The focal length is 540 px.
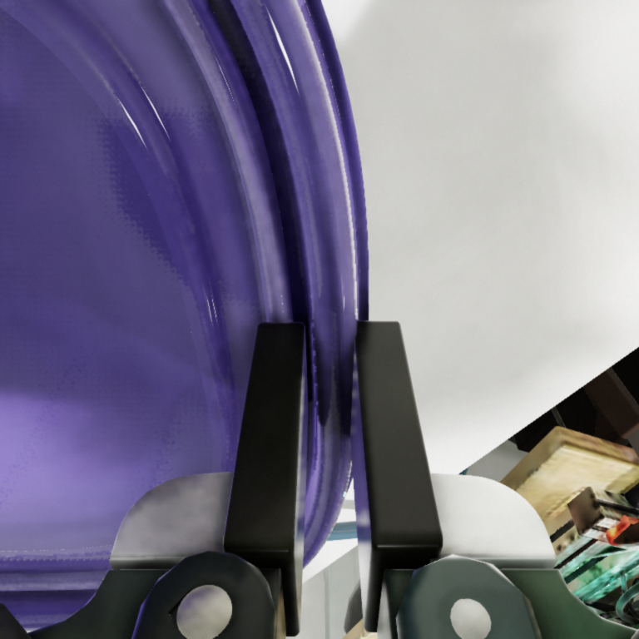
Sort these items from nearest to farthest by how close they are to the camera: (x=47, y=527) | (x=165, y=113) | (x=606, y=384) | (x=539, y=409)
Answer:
(x=165, y=113)
(x=47, y=527)
(x=539, y=409)
(x=606, y=384)

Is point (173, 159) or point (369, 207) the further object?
point (369, 207)

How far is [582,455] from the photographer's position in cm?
55.3

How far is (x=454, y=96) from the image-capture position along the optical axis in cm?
15.3

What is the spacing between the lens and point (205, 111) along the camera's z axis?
6.6cm

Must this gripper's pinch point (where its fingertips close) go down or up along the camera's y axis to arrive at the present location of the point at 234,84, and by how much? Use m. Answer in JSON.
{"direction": "up", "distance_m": 0.035}

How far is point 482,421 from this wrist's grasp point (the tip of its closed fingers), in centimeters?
16.9

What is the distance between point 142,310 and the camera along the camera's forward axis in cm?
8.2

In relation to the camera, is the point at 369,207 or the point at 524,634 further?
the point at 369,207

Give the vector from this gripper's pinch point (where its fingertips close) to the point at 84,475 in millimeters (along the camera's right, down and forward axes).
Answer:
(-48, 22, 18)

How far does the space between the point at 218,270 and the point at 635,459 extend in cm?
62.1

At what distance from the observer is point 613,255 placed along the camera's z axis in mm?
186

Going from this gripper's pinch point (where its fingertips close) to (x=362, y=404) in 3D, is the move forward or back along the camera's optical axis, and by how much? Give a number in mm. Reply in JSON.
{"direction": "back", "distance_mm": 21}

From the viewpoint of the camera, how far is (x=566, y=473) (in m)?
0.57

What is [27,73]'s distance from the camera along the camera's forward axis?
0.06 meters

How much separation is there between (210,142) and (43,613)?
12.6 centimetres

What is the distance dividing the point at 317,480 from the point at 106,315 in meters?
0.05

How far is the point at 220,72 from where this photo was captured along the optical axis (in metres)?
0.06

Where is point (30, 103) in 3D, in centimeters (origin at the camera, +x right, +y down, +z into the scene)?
(-3.4, -2.6, 6.4)

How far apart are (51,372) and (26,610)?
80 mm

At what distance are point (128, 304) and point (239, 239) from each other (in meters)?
0.02

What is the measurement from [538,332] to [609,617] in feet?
2.07

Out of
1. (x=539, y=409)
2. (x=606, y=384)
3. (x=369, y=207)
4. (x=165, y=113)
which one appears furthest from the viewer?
(x=606, y=384)

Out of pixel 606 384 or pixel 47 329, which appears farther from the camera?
pixel 606 384

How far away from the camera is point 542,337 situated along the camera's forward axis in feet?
0.68

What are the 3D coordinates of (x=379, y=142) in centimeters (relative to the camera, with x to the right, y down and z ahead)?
(1.8, -5.3, 16.2)

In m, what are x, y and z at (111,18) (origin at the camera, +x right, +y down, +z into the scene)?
(-0.023, -0.033, 0.060)
